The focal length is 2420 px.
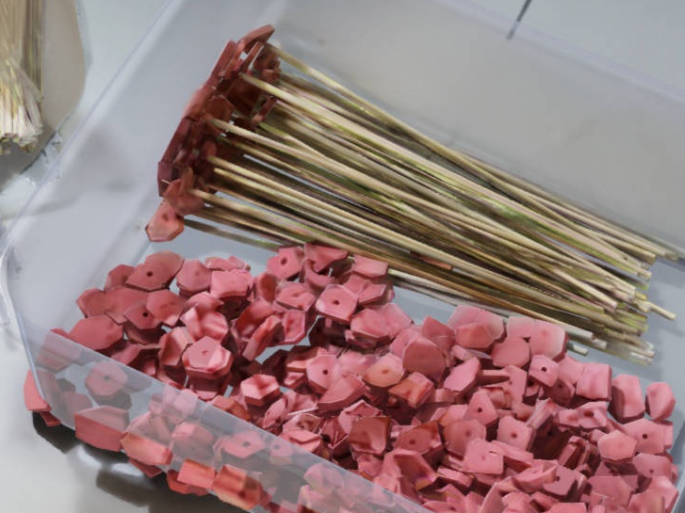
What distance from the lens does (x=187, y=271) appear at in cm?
98.1

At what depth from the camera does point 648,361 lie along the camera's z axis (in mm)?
980

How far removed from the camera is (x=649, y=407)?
3.173ft

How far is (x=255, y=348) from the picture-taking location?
0.952 metres

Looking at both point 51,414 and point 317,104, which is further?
point 317,104

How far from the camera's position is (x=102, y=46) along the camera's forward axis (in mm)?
1062

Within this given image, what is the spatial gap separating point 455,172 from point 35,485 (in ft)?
0.722

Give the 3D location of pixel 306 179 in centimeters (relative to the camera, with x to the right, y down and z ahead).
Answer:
(-1.5, -3.2, 100.7)

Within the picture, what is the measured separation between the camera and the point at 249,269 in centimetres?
98.4

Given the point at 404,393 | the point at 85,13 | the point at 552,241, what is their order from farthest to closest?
1. the point at 85,13
2. the point at 552,241
3. the point at 404,393

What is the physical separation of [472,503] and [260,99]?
8.89 inches

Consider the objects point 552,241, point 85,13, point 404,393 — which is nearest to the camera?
point 404,393

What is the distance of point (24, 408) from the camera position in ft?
3.162

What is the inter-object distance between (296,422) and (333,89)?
0.168 m

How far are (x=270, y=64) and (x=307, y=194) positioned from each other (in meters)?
0.064

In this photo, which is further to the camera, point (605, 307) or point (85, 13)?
point (85, 13)

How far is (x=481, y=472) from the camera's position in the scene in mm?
916

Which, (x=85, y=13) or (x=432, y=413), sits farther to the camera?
(x=85, y=13)

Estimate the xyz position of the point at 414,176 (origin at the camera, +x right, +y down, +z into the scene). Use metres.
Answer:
(0.030, -0.034, 1.018)

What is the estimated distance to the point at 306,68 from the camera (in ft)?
3.359

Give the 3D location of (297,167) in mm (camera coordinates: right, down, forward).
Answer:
(-19, -37, 1007)

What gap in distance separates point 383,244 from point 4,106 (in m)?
0.171

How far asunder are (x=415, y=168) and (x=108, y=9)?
162 mm
